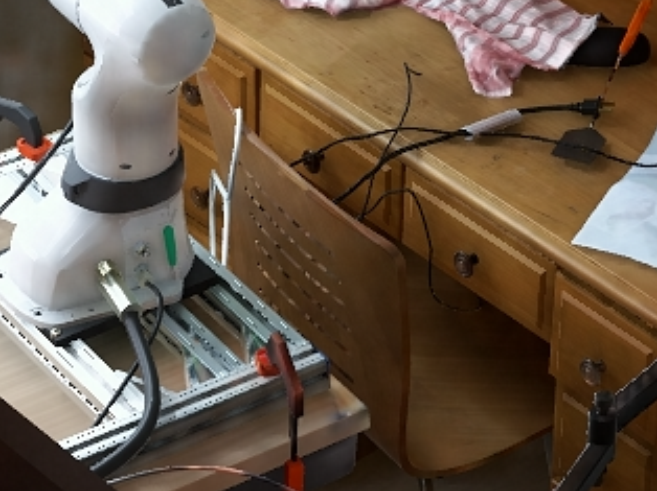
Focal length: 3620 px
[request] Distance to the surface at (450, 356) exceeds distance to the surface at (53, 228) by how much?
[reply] around 2.0 ft
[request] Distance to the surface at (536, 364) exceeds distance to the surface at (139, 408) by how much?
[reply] around 2.3 ft
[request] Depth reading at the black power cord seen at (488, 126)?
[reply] around 13.6 ft
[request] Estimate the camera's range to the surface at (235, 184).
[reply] around 13.9 ft
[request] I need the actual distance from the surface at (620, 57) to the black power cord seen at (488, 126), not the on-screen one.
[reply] around 0.6 ft
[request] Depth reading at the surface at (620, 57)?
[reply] around 13.9 ft
